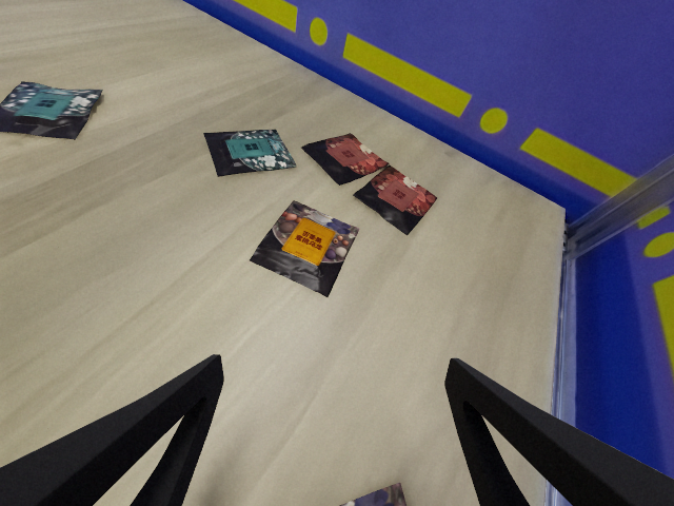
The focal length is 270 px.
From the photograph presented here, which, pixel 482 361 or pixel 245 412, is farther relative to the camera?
pixel 482 361

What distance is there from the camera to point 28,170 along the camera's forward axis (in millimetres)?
251

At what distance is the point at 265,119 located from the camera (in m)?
0.38

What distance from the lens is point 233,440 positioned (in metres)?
0.17

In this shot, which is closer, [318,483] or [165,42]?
[318,483]

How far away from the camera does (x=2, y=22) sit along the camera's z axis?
1.218ft

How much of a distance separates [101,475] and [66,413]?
167 millimetres

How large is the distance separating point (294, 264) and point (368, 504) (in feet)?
0.58

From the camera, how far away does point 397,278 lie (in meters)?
0.27

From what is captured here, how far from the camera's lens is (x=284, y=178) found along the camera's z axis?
1.050 ft

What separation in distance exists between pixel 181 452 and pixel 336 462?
12.9cm

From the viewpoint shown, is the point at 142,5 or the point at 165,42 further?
the point at 142,5

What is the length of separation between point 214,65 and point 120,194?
0.29 meters

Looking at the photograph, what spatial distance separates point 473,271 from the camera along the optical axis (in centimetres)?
30.2

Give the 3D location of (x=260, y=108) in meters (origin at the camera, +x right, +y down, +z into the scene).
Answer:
(-0.110, -0.208, 0.392)

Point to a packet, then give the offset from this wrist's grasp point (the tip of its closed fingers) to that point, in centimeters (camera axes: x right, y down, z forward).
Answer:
(63, 105), offset (-29.9, -20.7, 19.1)

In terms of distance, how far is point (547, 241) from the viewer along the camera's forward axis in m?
0.36

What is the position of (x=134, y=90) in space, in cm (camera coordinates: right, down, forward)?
(-26.1, -21.0, 35.1)
